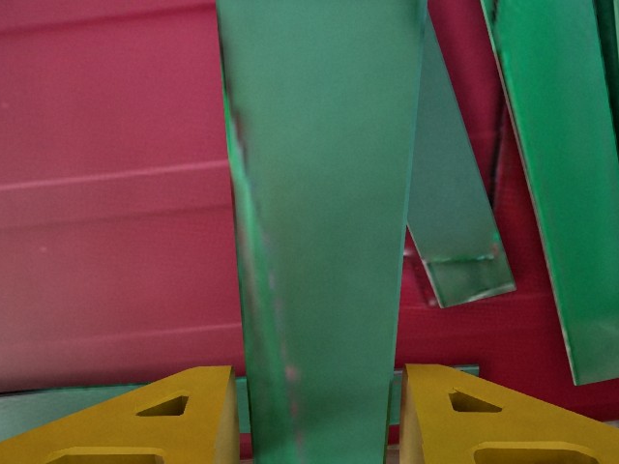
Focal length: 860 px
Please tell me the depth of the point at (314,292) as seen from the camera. 8.4 cm.
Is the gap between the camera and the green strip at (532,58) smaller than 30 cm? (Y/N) Y.
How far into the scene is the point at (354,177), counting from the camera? 7.5 cm.
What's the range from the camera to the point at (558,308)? 17.5 cm.
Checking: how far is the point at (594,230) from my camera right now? 16.3 cm.
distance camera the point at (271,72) 6.9 cm.
